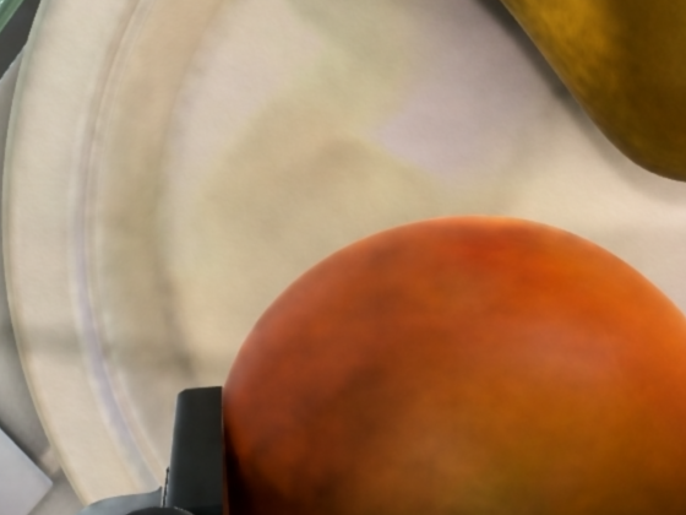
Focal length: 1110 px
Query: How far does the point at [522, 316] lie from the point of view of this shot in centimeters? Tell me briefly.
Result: In camera coordinates, the point at [522, 316] has a depth of 13.1 cm.
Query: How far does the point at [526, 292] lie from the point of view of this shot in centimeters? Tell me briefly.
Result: In camera coordinates, the point at [526, 292] has a depth of 13.5 cm.
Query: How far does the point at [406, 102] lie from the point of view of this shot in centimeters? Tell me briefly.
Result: In camera coordinates, the point at [406, 102] has a depth of 22.2 cm.
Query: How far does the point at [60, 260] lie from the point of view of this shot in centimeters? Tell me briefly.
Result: In camera coordinates, the point at [60, 260] has a depth of 20.7 cm.
